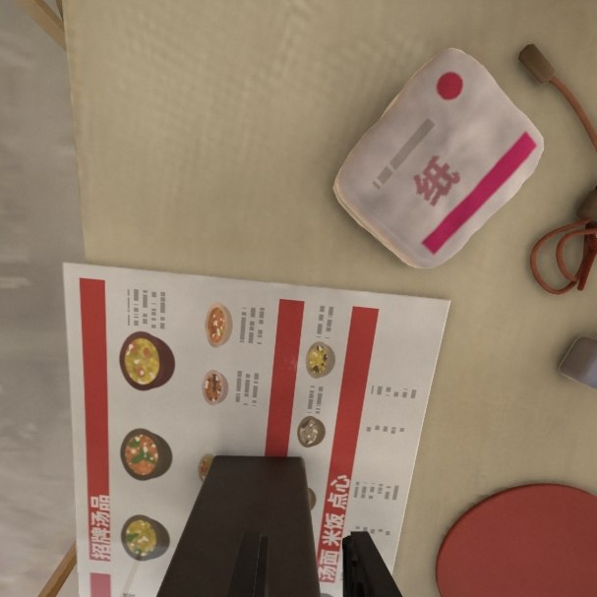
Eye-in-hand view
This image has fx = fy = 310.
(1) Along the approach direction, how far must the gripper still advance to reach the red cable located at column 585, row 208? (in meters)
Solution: 0.084
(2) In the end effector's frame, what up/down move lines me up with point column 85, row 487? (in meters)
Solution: down 0.041
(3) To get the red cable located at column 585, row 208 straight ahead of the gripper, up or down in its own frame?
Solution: up
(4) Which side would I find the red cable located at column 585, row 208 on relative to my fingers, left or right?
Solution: right
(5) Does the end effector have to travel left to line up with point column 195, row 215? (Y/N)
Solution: Y
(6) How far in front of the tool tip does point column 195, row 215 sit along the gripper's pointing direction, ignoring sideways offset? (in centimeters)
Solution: 10.1
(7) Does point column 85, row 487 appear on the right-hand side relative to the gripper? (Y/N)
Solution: N
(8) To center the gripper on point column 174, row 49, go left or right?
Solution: left
